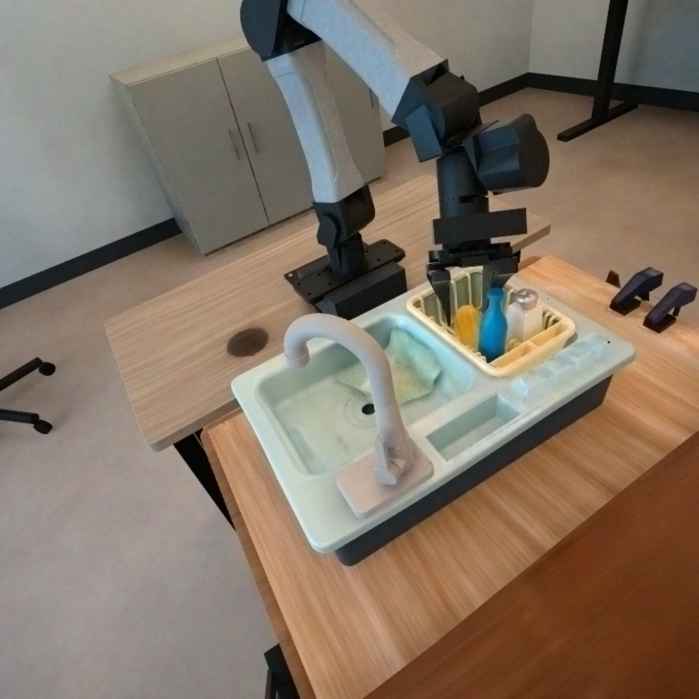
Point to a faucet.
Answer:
(392, 445)

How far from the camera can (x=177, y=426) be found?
2.287 feet

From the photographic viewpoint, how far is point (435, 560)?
0.463m

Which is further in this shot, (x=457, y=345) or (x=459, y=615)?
(x=457, y=345)

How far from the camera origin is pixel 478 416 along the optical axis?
503mm

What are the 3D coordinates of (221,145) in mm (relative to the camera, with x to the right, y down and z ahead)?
(-606, -969, 2217)

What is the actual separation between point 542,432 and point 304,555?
28.8cm

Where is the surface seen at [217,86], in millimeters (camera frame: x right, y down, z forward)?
(-586, -1171, 2085)

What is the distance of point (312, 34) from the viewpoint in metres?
0.597

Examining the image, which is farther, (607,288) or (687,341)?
(607,288)

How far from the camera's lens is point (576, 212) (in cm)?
219.0

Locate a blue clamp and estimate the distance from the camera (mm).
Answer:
(632, 290), 651 mm

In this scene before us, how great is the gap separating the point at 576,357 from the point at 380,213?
0.691 m

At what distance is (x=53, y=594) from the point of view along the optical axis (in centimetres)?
125.7

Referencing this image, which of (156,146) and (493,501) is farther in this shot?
(156,146)

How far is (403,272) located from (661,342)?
0.385 metres

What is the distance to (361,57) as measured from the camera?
51.7 cm

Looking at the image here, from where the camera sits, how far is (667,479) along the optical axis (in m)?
0.387

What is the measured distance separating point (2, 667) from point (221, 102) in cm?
215.5

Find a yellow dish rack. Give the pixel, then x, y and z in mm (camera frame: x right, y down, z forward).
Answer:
(544,346), at (218, -4, 523)
